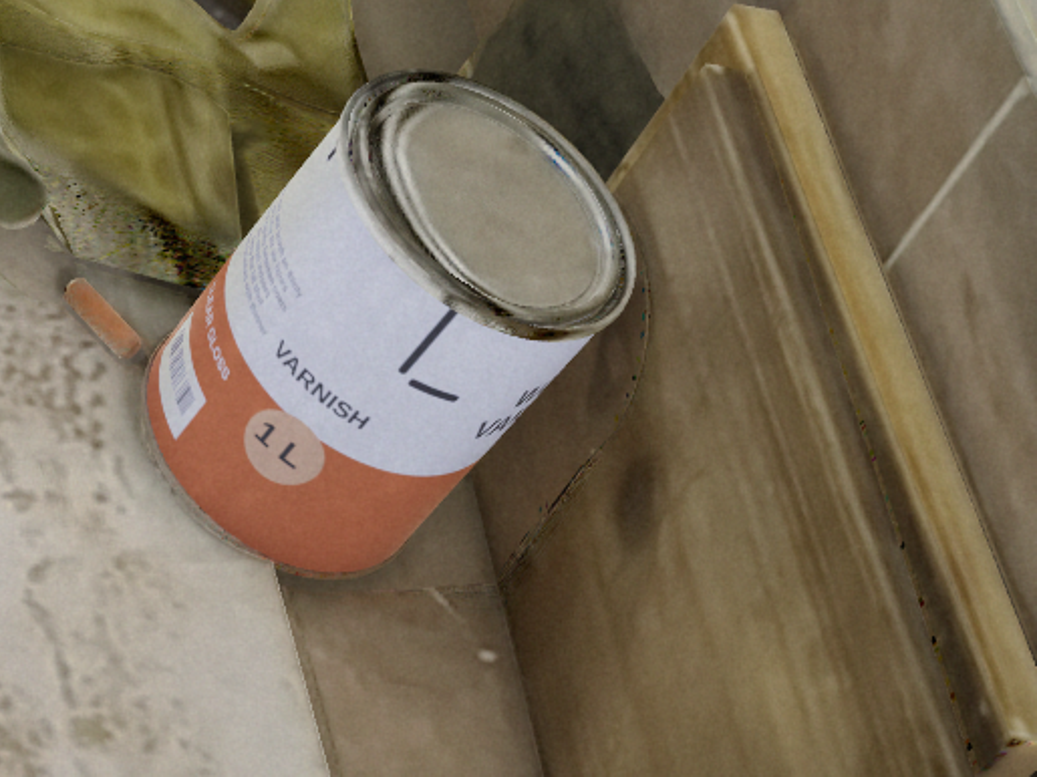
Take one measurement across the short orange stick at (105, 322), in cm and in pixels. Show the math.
Actual size ≈ 3.3 cm
Opposite edges: (69, 283), (135, 354)
Size in the image = √((135 − 69)² + (354 − 283)²) = 97 px
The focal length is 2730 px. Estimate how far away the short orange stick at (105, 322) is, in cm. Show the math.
Depth = focal length × actual size / size in the image = 2730 × 3.3 / 97 = 92.9 cm
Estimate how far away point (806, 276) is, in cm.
82.3
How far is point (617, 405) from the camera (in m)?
0.886
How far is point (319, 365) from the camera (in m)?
0.848
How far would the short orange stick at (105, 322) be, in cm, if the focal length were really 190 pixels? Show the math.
Depth = focal length × actual size / size in the image = 190 × 3.3 / 97 = 6.5 cm
